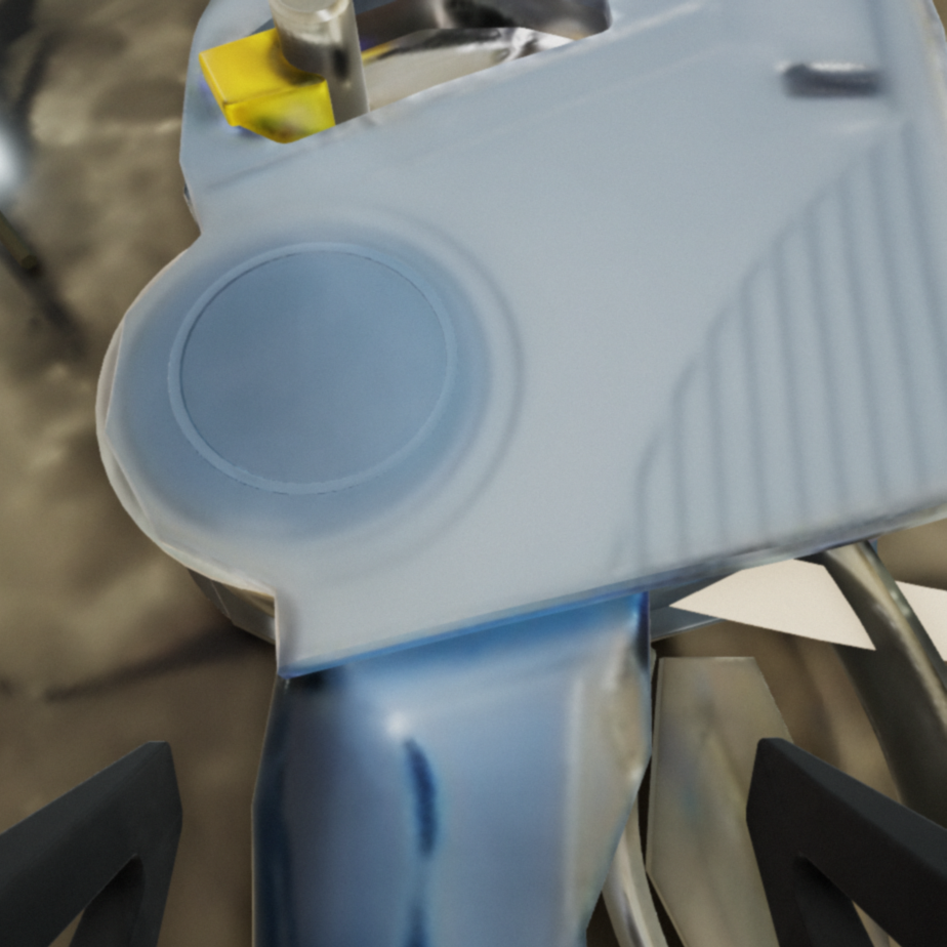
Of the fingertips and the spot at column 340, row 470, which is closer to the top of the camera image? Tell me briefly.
The spot at column 340, row 470 is nearer the top of the camera image than the fingertips.

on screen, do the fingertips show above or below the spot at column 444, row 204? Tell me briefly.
In the image, the fingertips are below the spot at column 444, row 204.

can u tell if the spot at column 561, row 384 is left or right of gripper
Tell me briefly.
Going by the photo, right.

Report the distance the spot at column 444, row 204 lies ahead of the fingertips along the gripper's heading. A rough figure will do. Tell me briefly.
5 centimetres or so.

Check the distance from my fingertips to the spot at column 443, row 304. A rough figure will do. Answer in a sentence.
It measures 7 centimetres.

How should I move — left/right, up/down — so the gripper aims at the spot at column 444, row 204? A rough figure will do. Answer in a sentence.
That's 0 centimetres to the left and 7 centimetres up.

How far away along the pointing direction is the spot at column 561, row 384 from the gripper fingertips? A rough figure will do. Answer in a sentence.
I'd say 3 centimetres.

